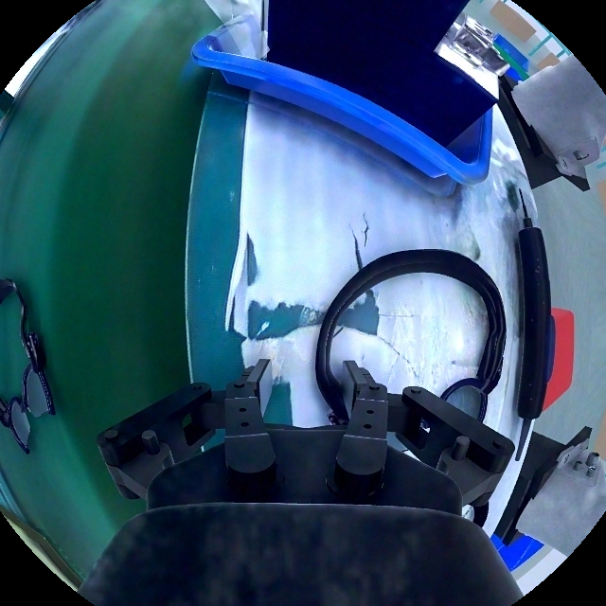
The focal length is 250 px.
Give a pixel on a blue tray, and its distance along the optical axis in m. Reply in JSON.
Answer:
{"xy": [477, 140], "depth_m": 0.132}

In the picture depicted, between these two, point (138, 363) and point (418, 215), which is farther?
point (418, 215)

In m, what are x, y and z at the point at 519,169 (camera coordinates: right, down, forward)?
(0.256, -0.159, 0.192)

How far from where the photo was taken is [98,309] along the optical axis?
14.4cm

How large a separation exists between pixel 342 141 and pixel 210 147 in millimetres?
100

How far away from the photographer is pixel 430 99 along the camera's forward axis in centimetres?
13.0

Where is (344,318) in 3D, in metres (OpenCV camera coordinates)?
(0.027, 0.010, 0.163)

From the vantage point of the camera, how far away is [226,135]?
156 millimetres

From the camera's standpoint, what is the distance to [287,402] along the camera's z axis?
0.157 m

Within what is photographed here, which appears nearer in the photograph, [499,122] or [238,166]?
[238,166]

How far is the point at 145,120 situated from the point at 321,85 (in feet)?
0.505

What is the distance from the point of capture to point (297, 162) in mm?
162

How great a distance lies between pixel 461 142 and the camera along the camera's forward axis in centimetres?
15.1

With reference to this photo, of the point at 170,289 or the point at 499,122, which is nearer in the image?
the point at 170,289

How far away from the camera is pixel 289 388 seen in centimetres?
15.8

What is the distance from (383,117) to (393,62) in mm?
60

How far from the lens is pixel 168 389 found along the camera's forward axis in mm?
149

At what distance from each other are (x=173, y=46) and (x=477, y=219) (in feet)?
1.210
